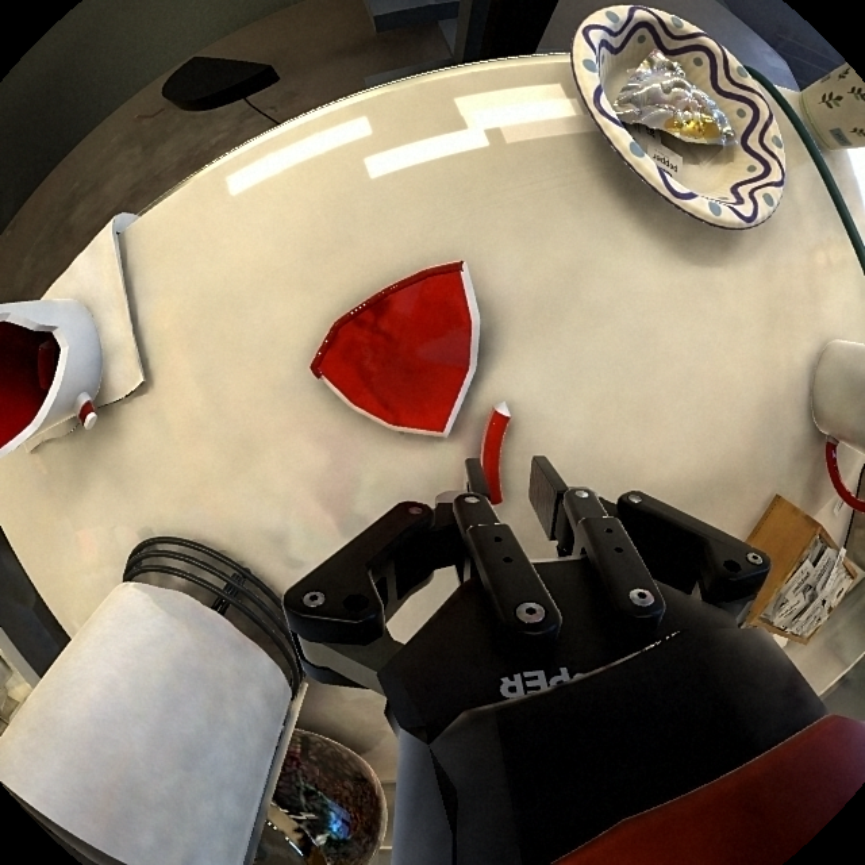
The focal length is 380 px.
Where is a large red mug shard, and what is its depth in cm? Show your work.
Position in the image: (388, 352)
Edge pixels: (354, 308), (475, 368)
Apparent size = sqrt((475 - 354)**2 + (368 - 308)**2) = 135 px
Physical size ~ 6.5 cm
Distance = focal length * physical size / apparent size = 380 * 6.5 / 135 = 18.3 cm
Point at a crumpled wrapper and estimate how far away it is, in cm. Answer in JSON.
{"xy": [648, 95], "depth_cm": 12.5}
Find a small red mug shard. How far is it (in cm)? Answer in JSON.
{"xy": [493, 426], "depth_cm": 18.7}
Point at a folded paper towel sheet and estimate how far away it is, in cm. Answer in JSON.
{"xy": [96, 279], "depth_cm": 16.3}
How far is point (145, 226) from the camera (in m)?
0.163
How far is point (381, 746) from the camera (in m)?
0.298
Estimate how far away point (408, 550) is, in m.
0.117
